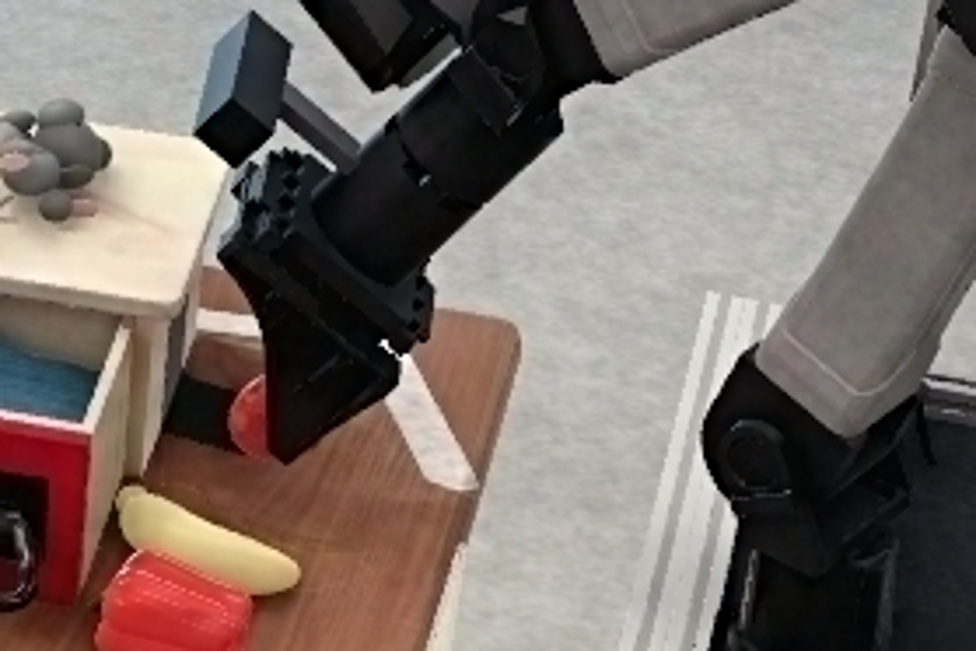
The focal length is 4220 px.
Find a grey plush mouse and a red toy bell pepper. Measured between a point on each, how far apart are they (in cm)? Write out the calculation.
Grey plush mouse: pixel (64, 159), depth ≈ 193.5 cm
Red toy bell pepper: pixel (208, 638), depth ≈ 179.5 cm
Gap in the image plane ≈ 22.0 cm
Depth gap = 193.5 - 179.5 = 14.0 cm
Distance = √(gap in the image plane² + depth gap²) = √(22.0² + 14.0²) = 26.1 cm
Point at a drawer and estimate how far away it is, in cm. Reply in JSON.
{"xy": [26, 540], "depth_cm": 181.3}
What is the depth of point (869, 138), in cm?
374.3
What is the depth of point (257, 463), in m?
1.967
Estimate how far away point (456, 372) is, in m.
2.058
